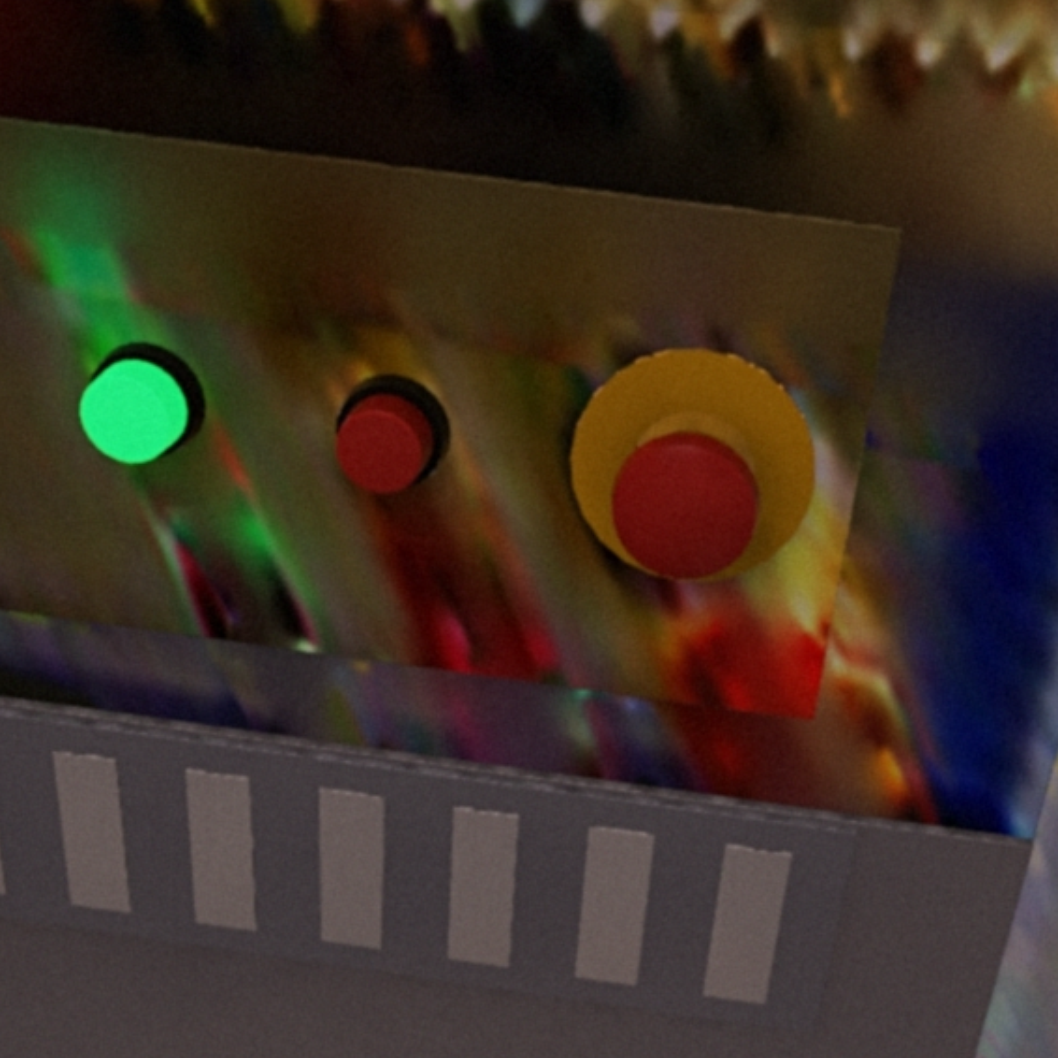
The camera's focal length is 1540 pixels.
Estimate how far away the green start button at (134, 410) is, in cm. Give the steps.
Physical span ≈ 2.9 cm
Edge pixels: (95, 443), (171, 379)
Span in the image = √((171 − 95)² + (443 − 379)²) = 99 px
Distance from the camera = focal length × physical span / span in the image = 1540 × 2.9 / 99 = 45.1 cm
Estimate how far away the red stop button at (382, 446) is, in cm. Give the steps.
Physical span ≈ 2.7 cm
Edge pixels: (362, 487), (405, 402)
Span in the image = √((405 − 362)² + (487 − 402)²) = 95 px
Distance from the camera = focal length × physical span / span in the image = 1540 × 2.7 / 95 = 43.8 cm
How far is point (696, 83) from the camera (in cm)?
40.1
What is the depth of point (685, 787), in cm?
51.1
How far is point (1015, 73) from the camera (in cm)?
39.2
